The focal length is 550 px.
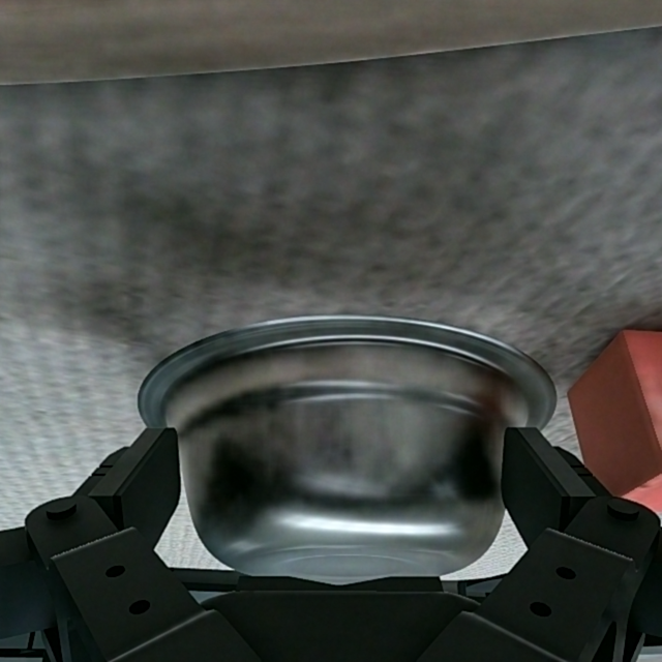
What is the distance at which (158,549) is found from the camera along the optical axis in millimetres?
376

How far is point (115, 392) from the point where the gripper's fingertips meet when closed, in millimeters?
70

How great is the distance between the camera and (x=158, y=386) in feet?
0.516

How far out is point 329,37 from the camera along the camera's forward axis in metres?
0.056

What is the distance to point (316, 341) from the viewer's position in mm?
134

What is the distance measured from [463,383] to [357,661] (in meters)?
0.082

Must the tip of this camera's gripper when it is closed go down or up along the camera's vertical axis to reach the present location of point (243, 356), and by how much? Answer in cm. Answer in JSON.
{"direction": "up", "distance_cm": 2.6}

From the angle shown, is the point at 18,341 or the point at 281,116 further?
the point at 18,341

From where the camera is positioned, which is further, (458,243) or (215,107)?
(458,243)

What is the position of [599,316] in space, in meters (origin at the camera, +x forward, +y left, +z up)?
(0.128, -0.063, 0.004)

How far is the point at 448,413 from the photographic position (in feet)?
0.447

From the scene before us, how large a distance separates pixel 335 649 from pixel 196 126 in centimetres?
7.6

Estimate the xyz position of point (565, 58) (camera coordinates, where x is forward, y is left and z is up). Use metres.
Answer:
(0.074, -0.032, 0.037)

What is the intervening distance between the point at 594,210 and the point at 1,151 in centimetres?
10.1

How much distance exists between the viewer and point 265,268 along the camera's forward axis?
0.113 meters

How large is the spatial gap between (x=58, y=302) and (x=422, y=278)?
3.20 inches

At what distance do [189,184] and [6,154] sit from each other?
29 millimetres

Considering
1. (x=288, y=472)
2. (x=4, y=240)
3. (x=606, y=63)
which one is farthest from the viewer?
(x=288, y=472)

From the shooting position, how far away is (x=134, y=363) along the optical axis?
14.8 centimetres

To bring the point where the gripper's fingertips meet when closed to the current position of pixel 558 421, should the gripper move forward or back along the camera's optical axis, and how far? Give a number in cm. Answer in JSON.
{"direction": "forward", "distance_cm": 3.3}

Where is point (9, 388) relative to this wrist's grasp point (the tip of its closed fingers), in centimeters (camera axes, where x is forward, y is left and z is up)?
(1.1, 9.7, 1.6)

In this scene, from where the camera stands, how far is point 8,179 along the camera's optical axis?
0.093 meters

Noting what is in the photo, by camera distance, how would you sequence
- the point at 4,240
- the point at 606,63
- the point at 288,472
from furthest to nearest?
the point at 288,472 → the point at 4,240 → the point at 606,63

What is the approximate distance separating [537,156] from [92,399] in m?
0.142

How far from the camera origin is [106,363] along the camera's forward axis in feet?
0.486

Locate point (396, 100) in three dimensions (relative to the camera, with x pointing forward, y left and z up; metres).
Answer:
(0.080, -0.010, 0.034)
